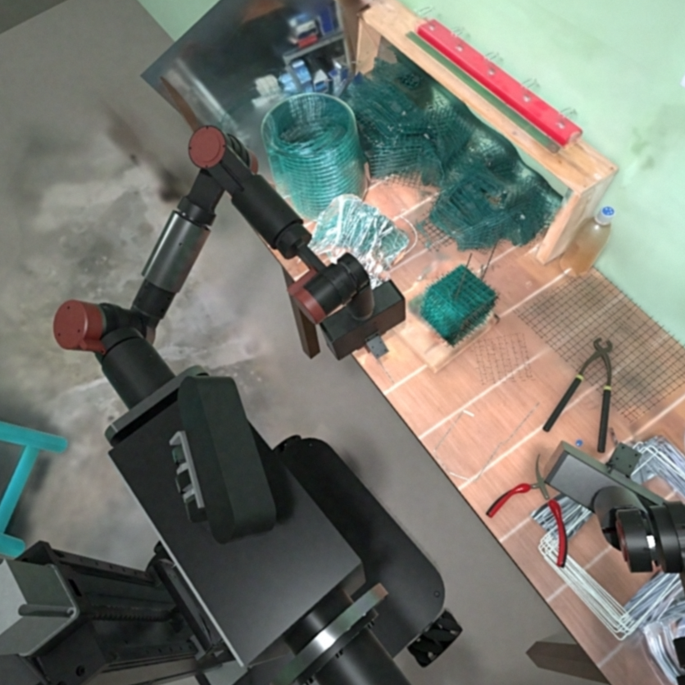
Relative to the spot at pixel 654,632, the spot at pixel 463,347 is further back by 0.244 m.
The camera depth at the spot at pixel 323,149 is 1.235 m.
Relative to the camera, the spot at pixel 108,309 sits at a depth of 0.833 m.
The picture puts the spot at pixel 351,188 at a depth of 1.237 m.
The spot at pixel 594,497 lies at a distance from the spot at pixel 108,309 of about 0.705 m.
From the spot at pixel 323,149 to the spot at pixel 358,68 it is 0.384 m.
